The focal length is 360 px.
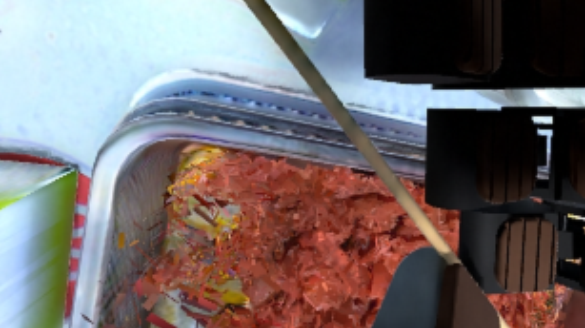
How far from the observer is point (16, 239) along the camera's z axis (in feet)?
0.665

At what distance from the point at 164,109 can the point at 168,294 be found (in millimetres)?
124

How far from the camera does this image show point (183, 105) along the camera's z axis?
181 mm

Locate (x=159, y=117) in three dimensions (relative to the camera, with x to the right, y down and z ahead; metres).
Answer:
(-0.051, -0.022, 0.171)

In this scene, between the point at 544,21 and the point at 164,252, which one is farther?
the point at 164,252

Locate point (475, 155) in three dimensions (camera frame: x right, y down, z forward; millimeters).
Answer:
(36, -2, 63)

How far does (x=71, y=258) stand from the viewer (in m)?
0.246

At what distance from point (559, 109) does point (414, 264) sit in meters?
0.047

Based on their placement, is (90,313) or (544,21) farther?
(90,313)

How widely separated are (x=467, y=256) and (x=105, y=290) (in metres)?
0.174

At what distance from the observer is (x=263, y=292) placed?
0.780ft

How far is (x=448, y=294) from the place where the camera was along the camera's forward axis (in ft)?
0.217

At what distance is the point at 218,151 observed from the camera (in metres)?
0.222

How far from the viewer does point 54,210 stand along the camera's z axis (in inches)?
8.58

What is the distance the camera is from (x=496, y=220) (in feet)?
0.257

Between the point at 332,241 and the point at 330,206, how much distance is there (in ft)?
0.067

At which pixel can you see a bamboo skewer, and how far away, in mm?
(263, 10), 55 mm

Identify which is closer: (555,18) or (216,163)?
(555,18)
